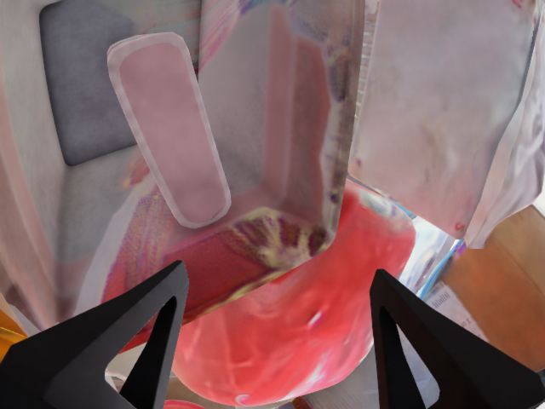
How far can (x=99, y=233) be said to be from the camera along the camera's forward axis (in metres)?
0.18

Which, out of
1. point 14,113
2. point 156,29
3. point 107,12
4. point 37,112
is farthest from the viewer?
point 156,29

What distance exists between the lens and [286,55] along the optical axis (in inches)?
6.25

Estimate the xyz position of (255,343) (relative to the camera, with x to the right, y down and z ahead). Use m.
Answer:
(-0.013, 0.103, 0.188)

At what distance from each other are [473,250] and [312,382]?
244 millimetres

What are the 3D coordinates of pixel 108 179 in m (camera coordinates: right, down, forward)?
(-0.156, -0.024, 0.233)

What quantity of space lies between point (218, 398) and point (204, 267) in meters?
0.13

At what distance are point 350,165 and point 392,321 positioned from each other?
237mm

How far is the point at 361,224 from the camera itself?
0.22 metres

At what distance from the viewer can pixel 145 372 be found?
8.1 cm

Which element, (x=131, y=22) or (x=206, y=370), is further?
(x=131, y=22)

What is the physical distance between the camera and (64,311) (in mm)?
127

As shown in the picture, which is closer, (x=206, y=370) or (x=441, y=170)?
(x=206, y=370)

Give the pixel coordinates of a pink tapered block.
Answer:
(203, 197)

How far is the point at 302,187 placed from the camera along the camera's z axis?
18.4 centimetres

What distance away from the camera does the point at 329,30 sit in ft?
0.41

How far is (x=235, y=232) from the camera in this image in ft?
0.61

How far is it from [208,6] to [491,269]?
1.410 feet
